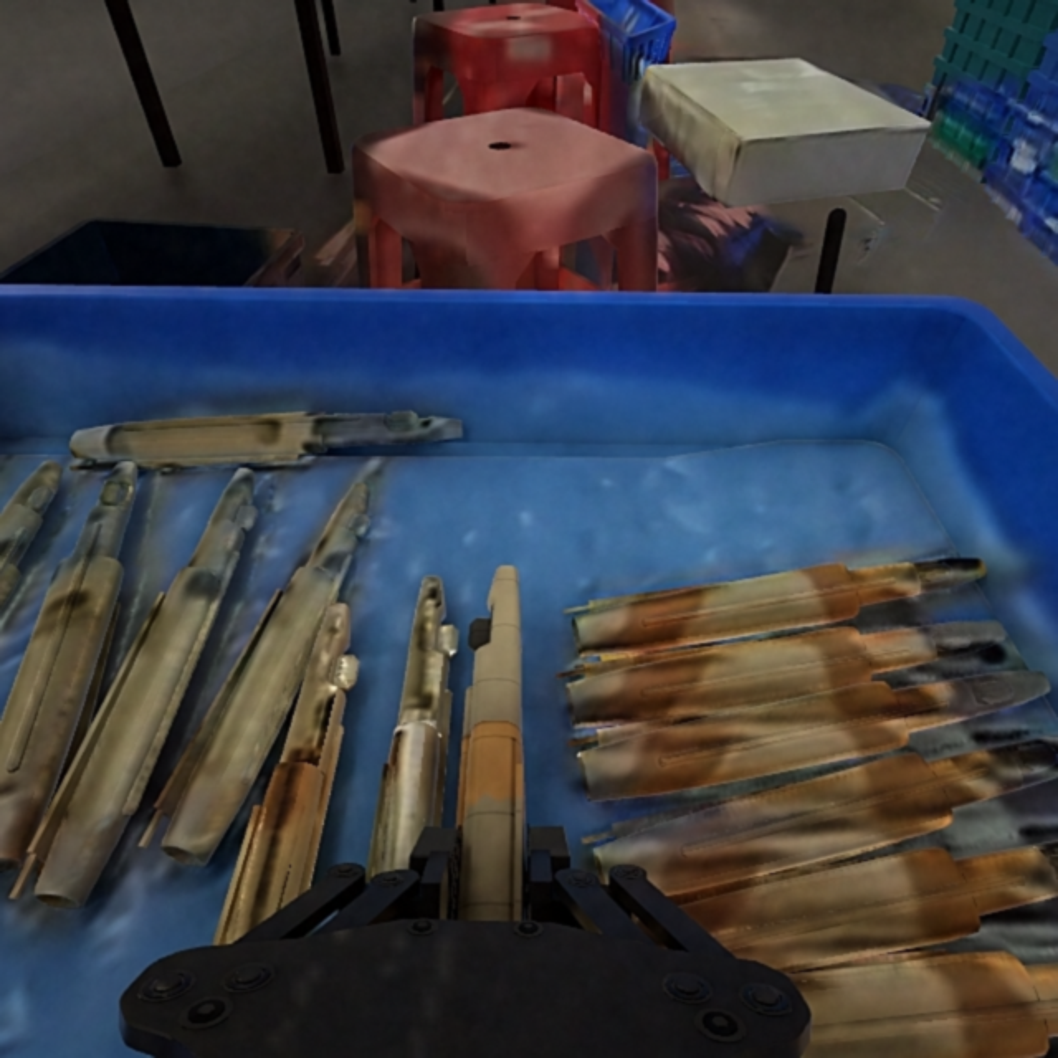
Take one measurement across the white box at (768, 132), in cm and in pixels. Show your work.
Real size ≈ 34.6 cm
Edges: (653, 138), (930, 124)
Size in the image = sqrt((930 - 653)^2 + (138 - 124)^2) = 277 px
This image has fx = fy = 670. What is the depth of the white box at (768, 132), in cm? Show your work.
Depth = focal length * real size / size in the image = 670 * 34.6 / 277 = 83.7 cm
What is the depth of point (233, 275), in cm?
120.5
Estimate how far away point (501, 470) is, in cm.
30.7
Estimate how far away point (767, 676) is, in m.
0.21
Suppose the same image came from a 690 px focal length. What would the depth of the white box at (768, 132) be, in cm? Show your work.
Depth = focal length * real size / size in the image = 690 * 34.6 / 277 = 86.2 cm
